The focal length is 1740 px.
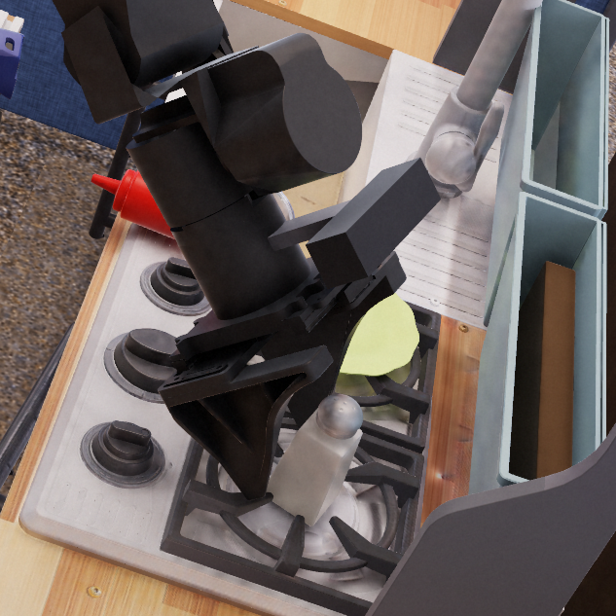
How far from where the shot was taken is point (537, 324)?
1.006m

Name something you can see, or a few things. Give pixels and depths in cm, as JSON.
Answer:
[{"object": "white salt shaker", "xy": [335, 439], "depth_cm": 95.2}, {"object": "stove knob", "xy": [126, 438], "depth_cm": 97.2}, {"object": "tap spout", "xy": [520, 15], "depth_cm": 121.7}]

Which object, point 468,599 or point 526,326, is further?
point 526,326

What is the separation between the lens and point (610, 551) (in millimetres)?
1278

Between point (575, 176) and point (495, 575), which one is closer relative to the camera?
point (495, 575)

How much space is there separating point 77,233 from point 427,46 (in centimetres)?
64.3

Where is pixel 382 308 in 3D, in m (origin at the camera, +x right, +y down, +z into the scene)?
(0.048, 0.001, 1.123)

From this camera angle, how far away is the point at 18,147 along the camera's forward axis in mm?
2063

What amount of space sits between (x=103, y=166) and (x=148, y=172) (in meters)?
1.210

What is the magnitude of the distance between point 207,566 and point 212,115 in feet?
0.823

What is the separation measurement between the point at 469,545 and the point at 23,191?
1243mm

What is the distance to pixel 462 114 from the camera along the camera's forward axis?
1.271 m

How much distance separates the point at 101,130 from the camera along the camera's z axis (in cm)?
205.1

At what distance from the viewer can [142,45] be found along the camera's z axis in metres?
0.865

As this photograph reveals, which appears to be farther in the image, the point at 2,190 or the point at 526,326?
the point at 2,190

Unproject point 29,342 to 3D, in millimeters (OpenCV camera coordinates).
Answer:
(-292, 36, 1826)

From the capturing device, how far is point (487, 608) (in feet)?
2.900

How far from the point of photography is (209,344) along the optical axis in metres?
0.917
